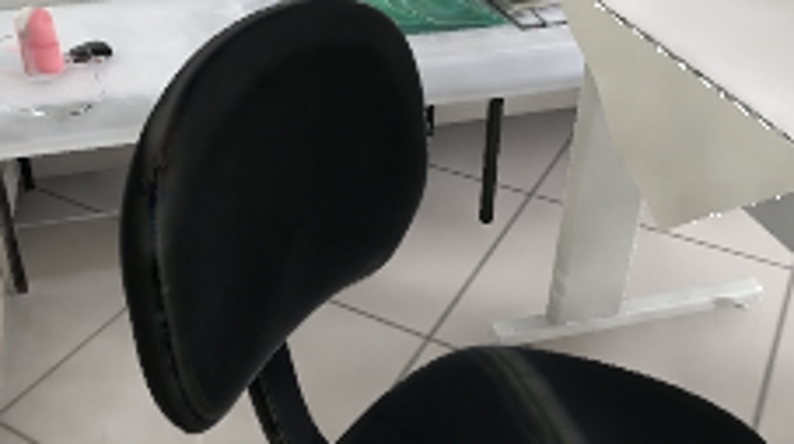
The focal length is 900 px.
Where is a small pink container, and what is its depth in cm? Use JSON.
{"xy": [47, 54], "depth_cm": 151.8}
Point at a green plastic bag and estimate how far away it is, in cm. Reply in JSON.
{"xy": [442, 12], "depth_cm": 171.0}
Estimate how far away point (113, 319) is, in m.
1.614
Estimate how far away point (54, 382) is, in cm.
148.7
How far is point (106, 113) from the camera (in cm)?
148.3
